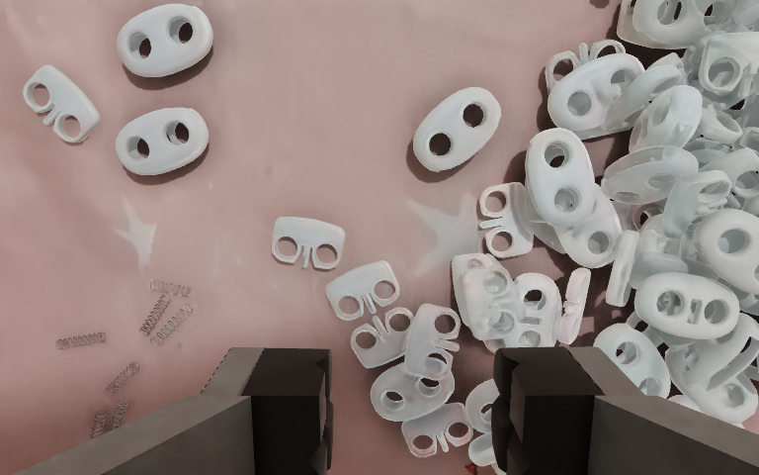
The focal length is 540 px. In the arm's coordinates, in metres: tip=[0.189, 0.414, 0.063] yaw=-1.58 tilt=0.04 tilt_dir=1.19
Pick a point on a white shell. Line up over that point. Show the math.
White shell: pixel (146, 125)
Where the gripper would land: (407, 287)
Offset right in the picture ≈ -0.060 m
Offset up in the picture ≈ 0.040 m
Picture right, in the arm's axes = (cos(yaw), sin(yaw)) = (cos(-1.58), sin(-1.58)) = (-0.009, -1.000)
Picture up, in the arm's axes = (-sin(yaw), cos(yaw)) = (1.000, -0.009)
Move = offset right · picture right + offset up · picture up = -0.060 · (-0.009, -1.000) + 0.040 · (1.000, -0.009) = (0.041, 0.060) m
Target = tip + move = (0.189, 0.414) + (0.041, 0.060) = (0.230, 0.474) m
Length of the move = √(0.041² + 0.060²) = 0.073 m
Lined up before the move (within 0.02 m)? 0.073 ≥ 0.02, so no
